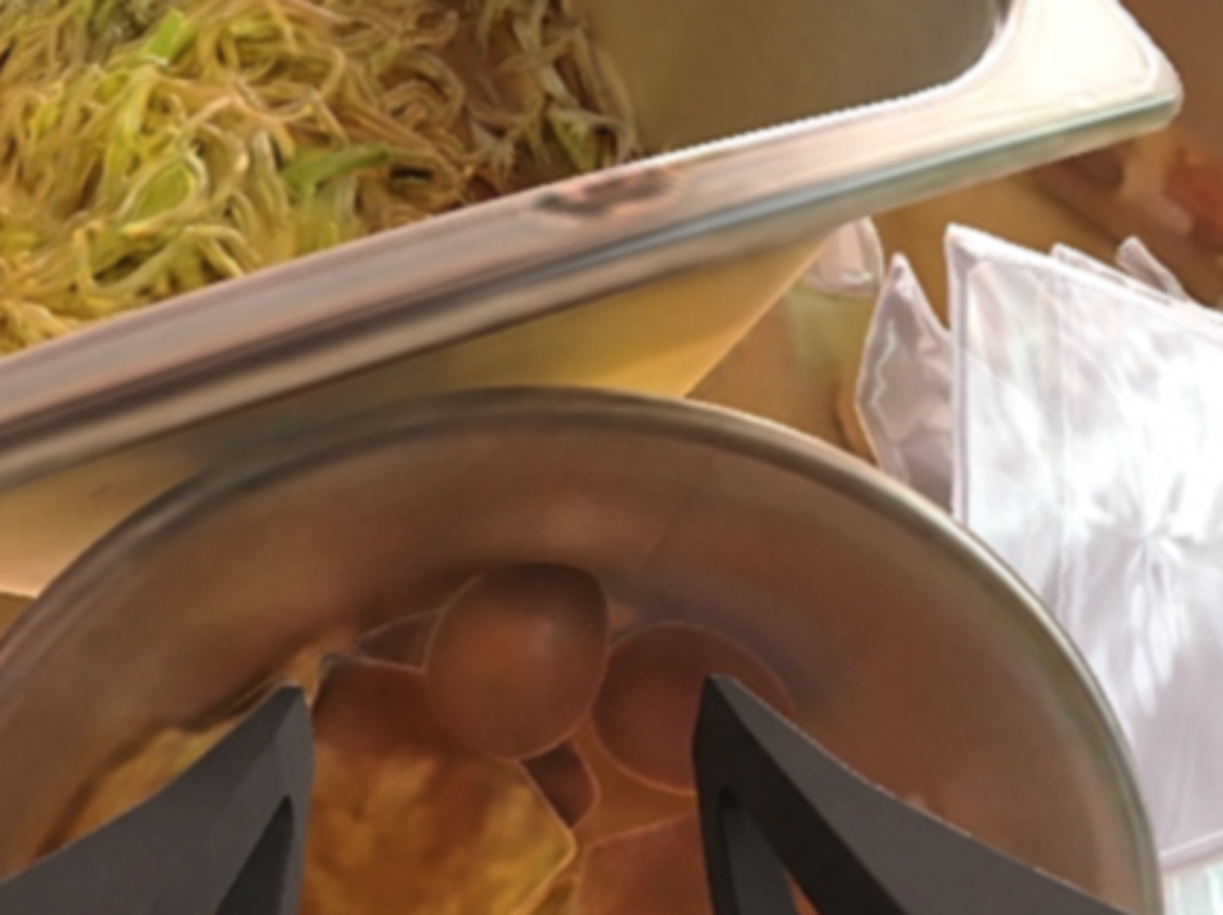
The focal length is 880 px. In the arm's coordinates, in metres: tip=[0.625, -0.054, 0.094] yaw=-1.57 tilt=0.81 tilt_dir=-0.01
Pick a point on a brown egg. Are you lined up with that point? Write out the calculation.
Brown egg: at (532, 670)
Going straight down, the gripper lands at: (491, 731)
Offset right in the image ≈ 0.008 m
Offset up in the image ≈ 0.012 m
Image right, in the arm's axes = (cos(yaw), sin(yaw)) = (cos(-1.57), sin(-1.57)) = (0.001, -1.000)
Image up, in the arm's axes = (-sin(yaw), cos(yaw)) = (1.000, 0.001)
Move = offset right × image right + offset up × image up = 0.008 × (0.001, -1.000) + 0.012 × (1.000, 0.001) = (0.012, -0.008) m
Target = tip + move = (0.625, -0.054) + (0.012, -0.008) = (0.637, -0.062) m
Length of the move = √(0.012² + (-0.008)²) = 0.014 m
Lined up (within 0.02 m)? 0.014 < 0.02, so yes
